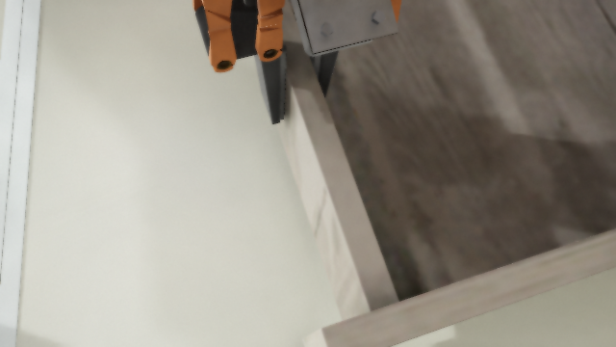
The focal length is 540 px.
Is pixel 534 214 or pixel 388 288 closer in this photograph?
pixel 388 288

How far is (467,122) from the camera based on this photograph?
1.048 ft

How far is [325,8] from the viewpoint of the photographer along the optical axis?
157mm

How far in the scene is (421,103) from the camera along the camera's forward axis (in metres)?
0.321

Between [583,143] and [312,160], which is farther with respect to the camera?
[583,143]

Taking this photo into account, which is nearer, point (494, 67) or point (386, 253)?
point (386, 253)

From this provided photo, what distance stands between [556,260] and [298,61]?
138 mm

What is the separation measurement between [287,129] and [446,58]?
11.5 cm

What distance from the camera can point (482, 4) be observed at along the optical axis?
34.8cm

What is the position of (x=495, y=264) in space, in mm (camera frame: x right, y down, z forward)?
(102, 49, 293)

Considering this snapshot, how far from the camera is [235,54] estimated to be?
0.691 ft

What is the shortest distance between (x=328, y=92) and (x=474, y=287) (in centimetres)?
15.5

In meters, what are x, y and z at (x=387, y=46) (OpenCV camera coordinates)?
(0.049, -0.078, 0.333)

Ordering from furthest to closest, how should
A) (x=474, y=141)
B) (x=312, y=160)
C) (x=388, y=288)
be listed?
(x=474, y=141), (x=312, y=160), (x=388, y=288)

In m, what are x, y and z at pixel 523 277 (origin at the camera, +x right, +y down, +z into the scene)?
(0.083, 0.040, 0.208)

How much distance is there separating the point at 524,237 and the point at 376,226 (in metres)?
0.082

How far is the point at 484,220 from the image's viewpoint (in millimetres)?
301

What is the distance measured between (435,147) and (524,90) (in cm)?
7.0

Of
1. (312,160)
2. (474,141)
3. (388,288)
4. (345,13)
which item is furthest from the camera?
(474,141)

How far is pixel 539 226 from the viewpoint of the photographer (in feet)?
0.989

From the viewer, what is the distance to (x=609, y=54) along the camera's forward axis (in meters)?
0.342

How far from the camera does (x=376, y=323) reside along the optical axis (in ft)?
0.653

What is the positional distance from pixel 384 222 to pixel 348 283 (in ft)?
0.205
